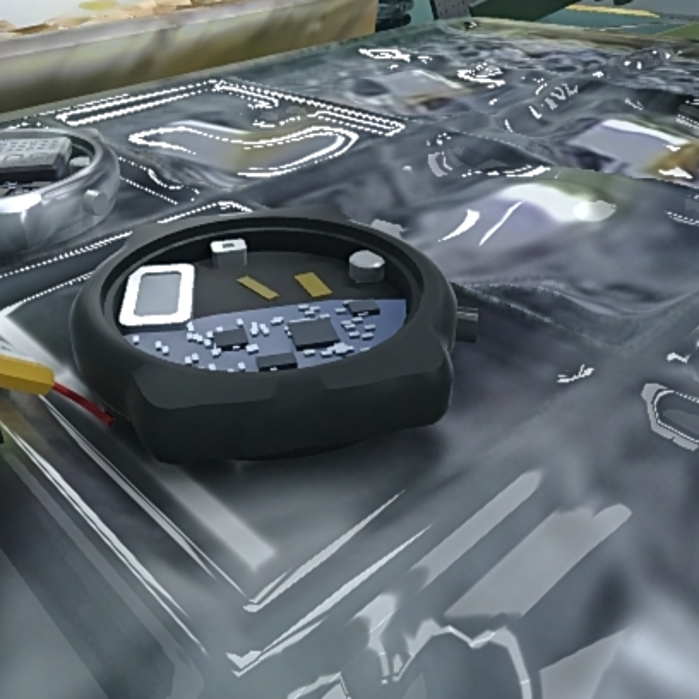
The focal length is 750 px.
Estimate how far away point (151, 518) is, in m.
0.069
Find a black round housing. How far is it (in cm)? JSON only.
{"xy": [197, 377], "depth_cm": 7.1}
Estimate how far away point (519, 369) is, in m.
0.086
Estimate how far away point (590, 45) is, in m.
0.239
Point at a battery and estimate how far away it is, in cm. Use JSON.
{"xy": [9, 372], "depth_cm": 7.5}
